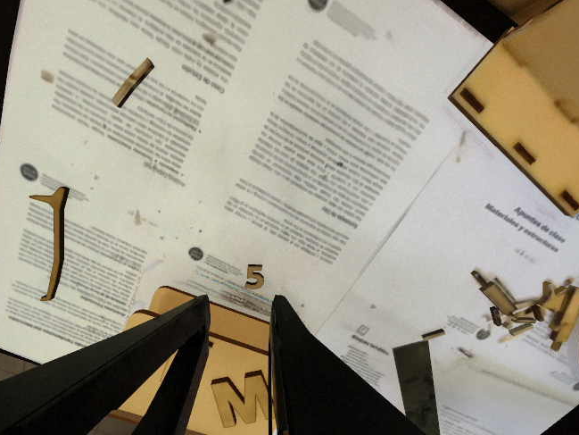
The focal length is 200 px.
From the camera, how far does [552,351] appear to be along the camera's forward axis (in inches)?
5.98

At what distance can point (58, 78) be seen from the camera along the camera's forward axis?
88 mm

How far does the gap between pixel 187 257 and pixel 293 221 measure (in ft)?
0.22

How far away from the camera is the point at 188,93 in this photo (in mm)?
95

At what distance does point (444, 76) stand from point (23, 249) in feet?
0.81

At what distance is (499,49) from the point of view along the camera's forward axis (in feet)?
0.33

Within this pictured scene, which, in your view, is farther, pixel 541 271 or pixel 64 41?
pixel 541 271

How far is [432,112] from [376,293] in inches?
4.11

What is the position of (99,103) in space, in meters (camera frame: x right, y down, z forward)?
(-0.095, -0.056, 0.092)

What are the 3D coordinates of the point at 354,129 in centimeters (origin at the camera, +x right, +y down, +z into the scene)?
(3.2, -4.4, 10.5)

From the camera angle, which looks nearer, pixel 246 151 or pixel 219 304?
pixel 246 151

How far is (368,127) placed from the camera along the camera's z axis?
0.11 metres

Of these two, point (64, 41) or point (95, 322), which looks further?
point (95, 322)

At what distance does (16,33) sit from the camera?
0.08m

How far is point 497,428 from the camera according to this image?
0.555 ft

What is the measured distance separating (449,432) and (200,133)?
285 millimetres

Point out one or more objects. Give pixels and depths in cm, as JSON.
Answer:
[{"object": "dark grey rectangular plate", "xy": [411, 389], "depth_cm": 15.2}, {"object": "wooden offcut", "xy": [576, 304], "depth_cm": 13.7}, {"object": "forked wooden stick", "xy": [60, 196], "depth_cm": 9.9}]

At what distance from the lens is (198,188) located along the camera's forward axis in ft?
0.35
